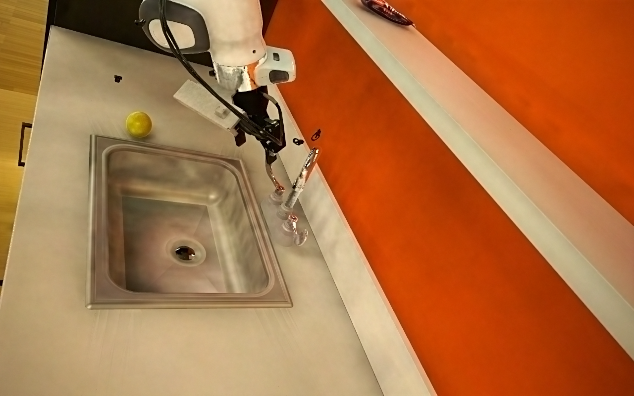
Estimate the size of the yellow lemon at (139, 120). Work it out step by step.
Real size ≈ 6.1 cm
Endpoints: (139, 111), (139, 137)
Size in the image = 137 − 111 = 26 px
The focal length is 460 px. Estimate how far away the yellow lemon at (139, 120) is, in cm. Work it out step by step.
Depth = focal length × real size / size in the image = 460 × 6.1 / 26 = 107.9 cm
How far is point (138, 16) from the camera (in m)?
1.400
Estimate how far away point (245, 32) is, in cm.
66.0
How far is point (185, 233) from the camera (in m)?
1.091
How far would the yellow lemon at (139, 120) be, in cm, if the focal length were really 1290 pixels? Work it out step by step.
Depth = focal length × real size / size in the image = 1290 × 6.1 / 26 = 302.7 cm
